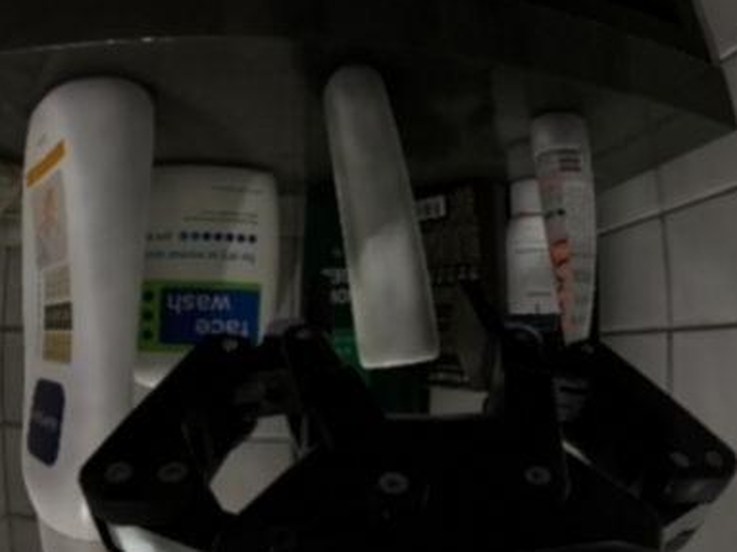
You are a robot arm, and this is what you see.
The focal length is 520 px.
Prompt: need width of the white container at (x=362, y=137)
Response: roughly 28mm

Prompt: Need depth of the white container at (x=362, y=137) from the camera.
Response: roughly 180mm

